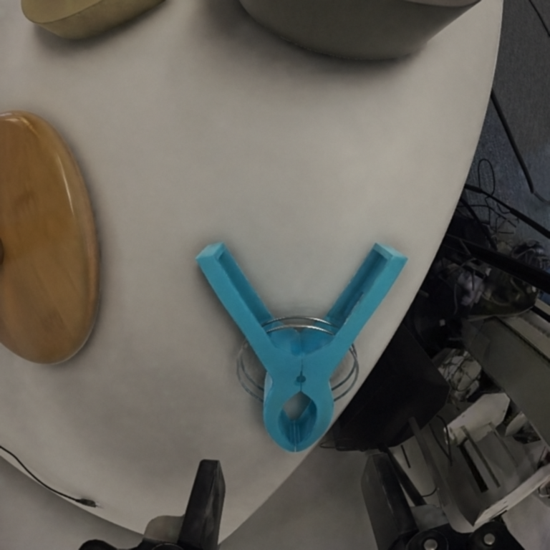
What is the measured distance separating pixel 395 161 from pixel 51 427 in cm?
34.3

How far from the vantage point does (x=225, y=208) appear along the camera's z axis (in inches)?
4.39

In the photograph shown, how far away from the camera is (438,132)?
0.098 m

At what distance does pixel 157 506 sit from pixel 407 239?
36.2 centimetres

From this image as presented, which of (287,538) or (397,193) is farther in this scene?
(287,538)

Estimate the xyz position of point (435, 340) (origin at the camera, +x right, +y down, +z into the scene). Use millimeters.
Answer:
(602, 246, 893)

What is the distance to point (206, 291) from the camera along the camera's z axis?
0.124 m

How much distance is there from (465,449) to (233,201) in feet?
3.622

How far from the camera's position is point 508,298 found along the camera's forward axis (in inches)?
19.46

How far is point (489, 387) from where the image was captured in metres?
0.883

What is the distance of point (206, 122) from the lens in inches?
3.91

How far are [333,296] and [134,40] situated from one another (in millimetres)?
157

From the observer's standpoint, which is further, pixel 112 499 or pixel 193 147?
pixel 112 499

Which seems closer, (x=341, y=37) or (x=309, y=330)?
(x=341, y=37)

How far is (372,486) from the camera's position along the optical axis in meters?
0.074

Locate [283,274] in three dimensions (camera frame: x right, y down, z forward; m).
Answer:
(0.004, 0.000, 0.121)

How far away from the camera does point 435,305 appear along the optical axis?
844 mm
